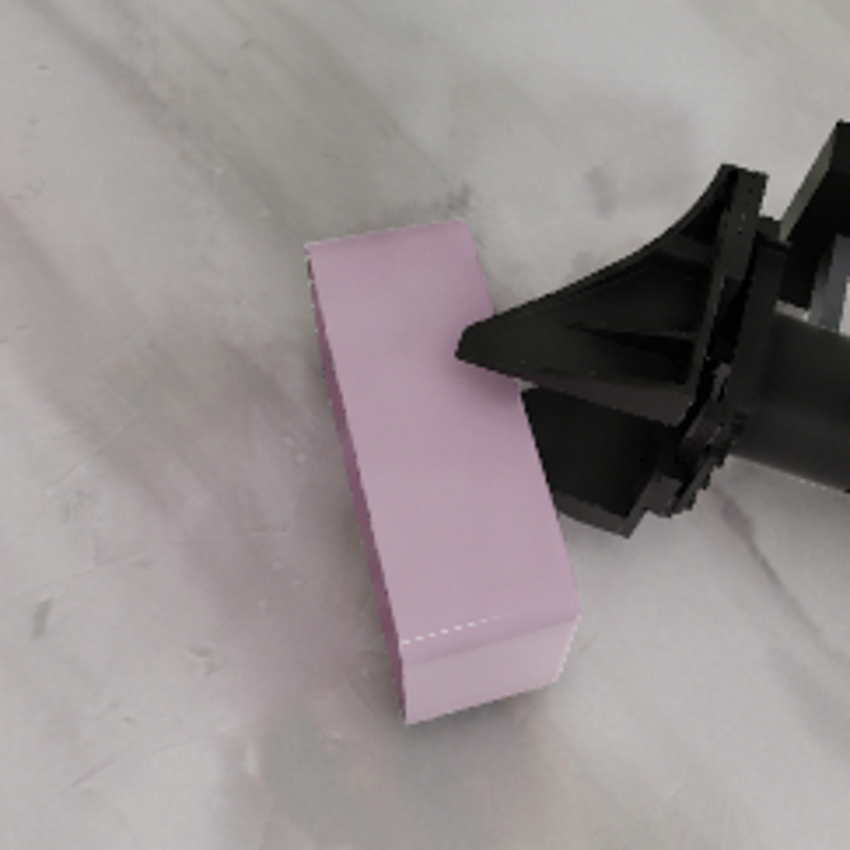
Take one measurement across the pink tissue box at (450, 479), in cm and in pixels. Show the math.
True span ≈ 17.4 cm
Edge pixels: (392, 227), (500, 695)
Span in the image = √((500 - 392)² + (695 - 227)²) = 480 px
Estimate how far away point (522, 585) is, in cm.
46.5
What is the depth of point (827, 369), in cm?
50.8
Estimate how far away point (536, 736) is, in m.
0.548
